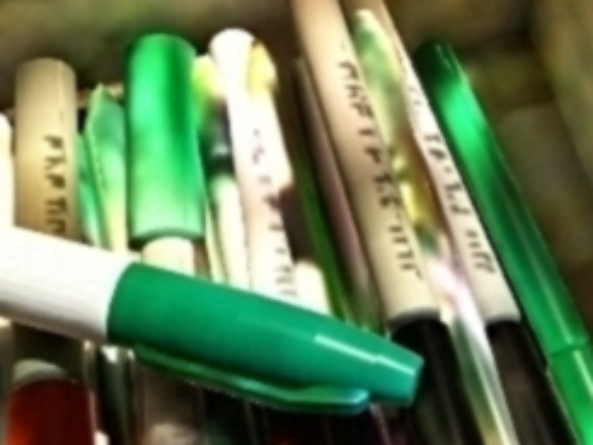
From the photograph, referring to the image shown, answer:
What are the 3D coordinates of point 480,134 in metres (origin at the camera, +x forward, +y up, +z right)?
(0.292, 0.020, 0.042)

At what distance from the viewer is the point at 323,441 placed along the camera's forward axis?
0.23m

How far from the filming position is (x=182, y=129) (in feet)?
0.90

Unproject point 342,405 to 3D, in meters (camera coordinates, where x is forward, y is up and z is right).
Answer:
(0.214, -0.031, 0.008)

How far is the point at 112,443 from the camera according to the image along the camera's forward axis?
9.60 inches

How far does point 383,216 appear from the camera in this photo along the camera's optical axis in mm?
245

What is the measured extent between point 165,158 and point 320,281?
4.5cm

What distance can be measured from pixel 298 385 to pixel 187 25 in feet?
0.35

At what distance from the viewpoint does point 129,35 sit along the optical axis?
0.959 feet

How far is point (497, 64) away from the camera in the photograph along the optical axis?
1.026ft

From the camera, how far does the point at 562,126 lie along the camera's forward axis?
30.1 centimetres

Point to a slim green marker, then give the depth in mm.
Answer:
(524, 264), 273 mm

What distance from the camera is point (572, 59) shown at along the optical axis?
0.28 m
